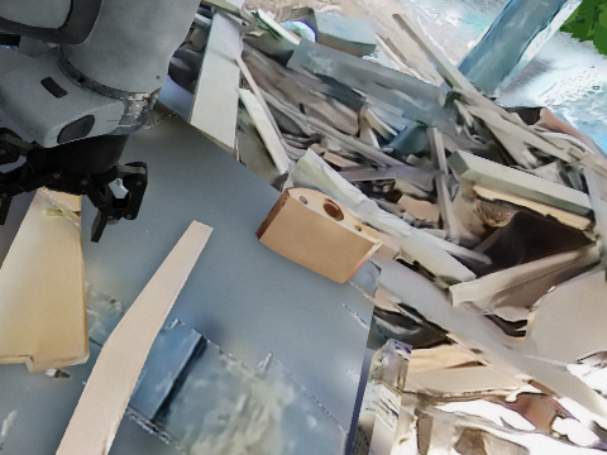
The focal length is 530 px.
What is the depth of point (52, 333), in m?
0.477
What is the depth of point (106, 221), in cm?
54.6
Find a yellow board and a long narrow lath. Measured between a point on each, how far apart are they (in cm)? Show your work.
Yellow board: at (48, 287), depth ~ 50.9 cm
Long narrow lath: at (127, 358), depth ~ 49.2 cm
Difference across the image ~ 10.0 cm
Depth difference = 50.9 - 49.2 = 1.7 cm
Straight-line distance = sqrt(difference across the image**2 + depth difference**2) = sqrt(10.0**2 + 1.7**2) = 10.1 cm
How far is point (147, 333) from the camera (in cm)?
52.1
